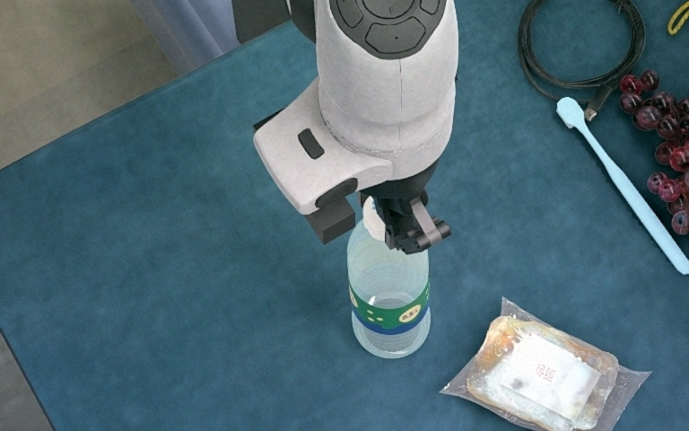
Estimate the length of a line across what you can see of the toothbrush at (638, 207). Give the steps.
True size ≈ 19.0 cm
Edge pixels: (560, 98), (685, 273)
Size in the image = √((685 − 560)² + (273 − 98)²) = 215 px
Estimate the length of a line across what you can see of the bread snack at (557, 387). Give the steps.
True size ≈ 12.6 cm
Edge pixels: (480, 348), (618, 418)
Size in the image = √((618 − 480)² + (418 − 348)²) = 155 px
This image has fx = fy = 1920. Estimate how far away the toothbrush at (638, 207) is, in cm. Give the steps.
Distance from the camera = focal length × true size / size in the image = 1920 × 19.0 / 215 = 169.7 cm
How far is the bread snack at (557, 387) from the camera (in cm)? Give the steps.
Distance from the camera = focal length × true size / size in the image = 1920 × 12.6 / 155 = 156.1 cm
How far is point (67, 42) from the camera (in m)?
2.590
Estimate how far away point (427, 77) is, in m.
1.147
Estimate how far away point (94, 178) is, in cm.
168.8
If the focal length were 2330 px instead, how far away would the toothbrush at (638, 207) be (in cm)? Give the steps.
Distance from the camera = focal length × true size / size in the image = 2330 × 19.0 / 215 = 205.9 cm
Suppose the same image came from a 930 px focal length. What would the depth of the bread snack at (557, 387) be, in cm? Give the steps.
Distance from the camera = focal length × true size / size in the image = 930 × 12.6 / 155 = 75.6 cm
